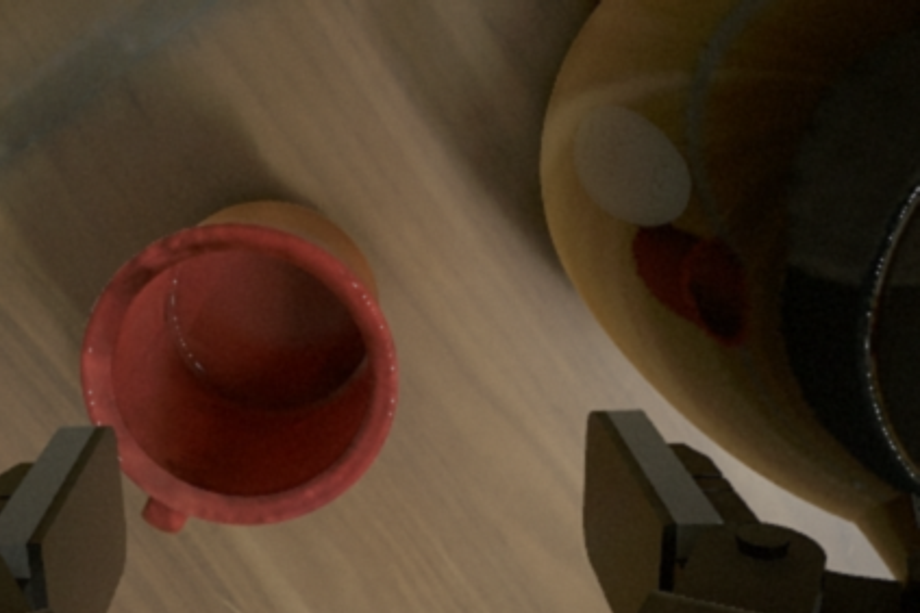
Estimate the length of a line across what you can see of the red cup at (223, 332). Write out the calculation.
Real size ≈ 9.2 cm
Endpoints: (176, 232), (310, 512)
Size in the image = √((310 - 176)² + (512 - 232)²) = 310 px
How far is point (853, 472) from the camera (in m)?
0.21
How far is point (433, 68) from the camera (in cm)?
37.2
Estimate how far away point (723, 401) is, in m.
0.24
